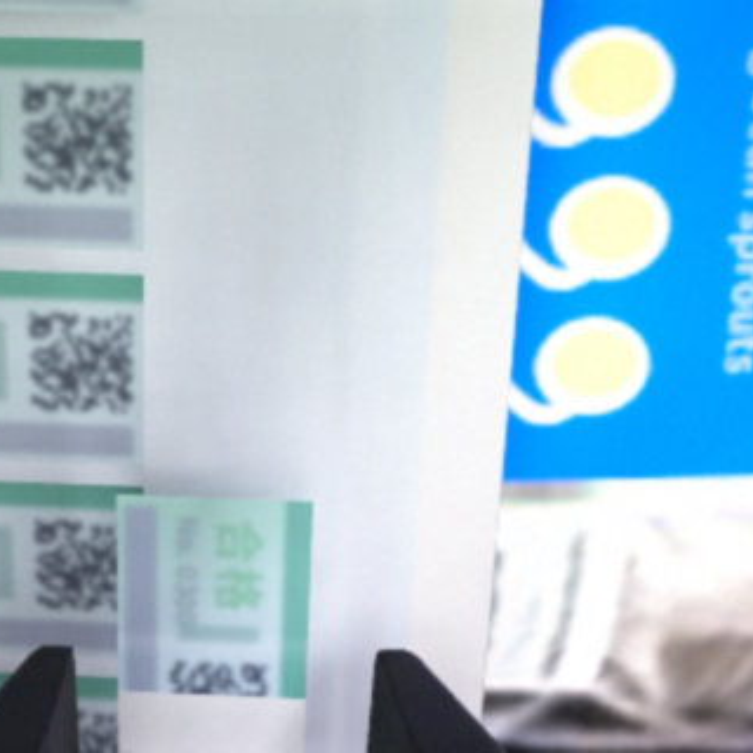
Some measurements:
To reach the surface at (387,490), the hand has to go right.
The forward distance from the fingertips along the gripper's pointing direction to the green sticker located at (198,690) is 0.009 metres.
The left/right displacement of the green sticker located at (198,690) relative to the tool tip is 0.002 metres to the left.
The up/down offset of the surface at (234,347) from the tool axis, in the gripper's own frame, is 0.025 metres up.
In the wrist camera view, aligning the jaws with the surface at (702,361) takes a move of 0.043 metres to the right and 0.021 metres up.
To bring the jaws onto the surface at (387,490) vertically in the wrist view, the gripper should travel 0.012 metres up.
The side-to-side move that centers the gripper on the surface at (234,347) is 0.001 metres to the right.
